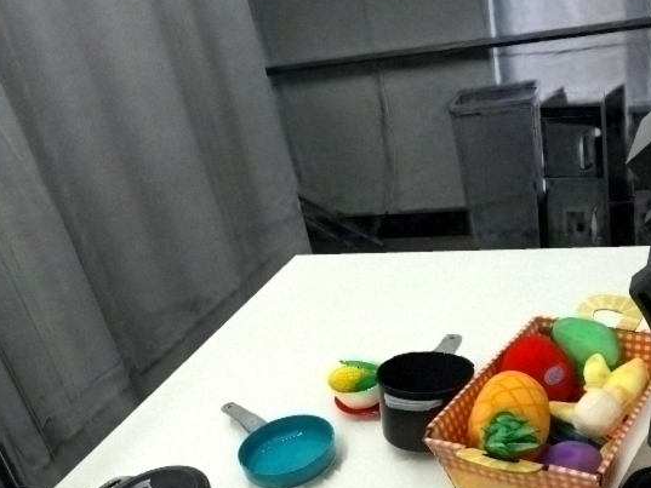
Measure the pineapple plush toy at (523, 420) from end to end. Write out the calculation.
True span ≈ 7.7 cm
Edge pixels: (476, 400), (549, 431)
Span in the image = √((549 − 476)² + (431 − 400)²) = 79 px
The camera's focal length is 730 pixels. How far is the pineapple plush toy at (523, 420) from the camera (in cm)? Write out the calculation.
Distance from the camera = focal length × true span / span in the image = 730 × 7.7 / 79 = 71.2 cm
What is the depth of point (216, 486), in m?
0.845
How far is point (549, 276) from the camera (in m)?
1.221
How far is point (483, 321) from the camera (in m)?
1.113
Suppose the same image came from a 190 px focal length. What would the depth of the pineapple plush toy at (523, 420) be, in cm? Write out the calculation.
Distance from the camera = focal length × true span / span in the image = 190 × 7.7 / 79 = 18.5 cm
